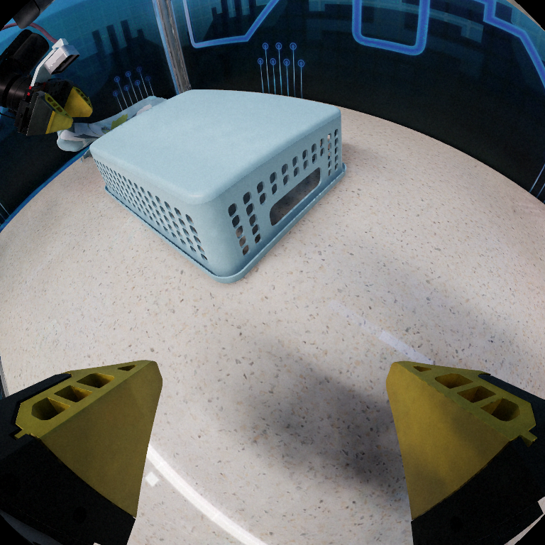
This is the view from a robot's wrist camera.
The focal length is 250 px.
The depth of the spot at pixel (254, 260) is 20.6 cm.
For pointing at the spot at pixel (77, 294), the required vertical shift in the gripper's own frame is down.
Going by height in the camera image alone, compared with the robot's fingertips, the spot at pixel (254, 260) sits higher.
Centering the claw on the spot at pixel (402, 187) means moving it 15.4 cm to the right and 6.8 cm up.
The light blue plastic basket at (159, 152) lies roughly 19.9 cm from the fingertips.
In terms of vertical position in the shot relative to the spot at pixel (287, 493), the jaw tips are further up.
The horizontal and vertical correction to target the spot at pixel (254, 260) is 1.6 cm to the left and 0.4 cm up.
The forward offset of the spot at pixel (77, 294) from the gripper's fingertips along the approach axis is 11.7 cm.
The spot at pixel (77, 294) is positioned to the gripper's left.
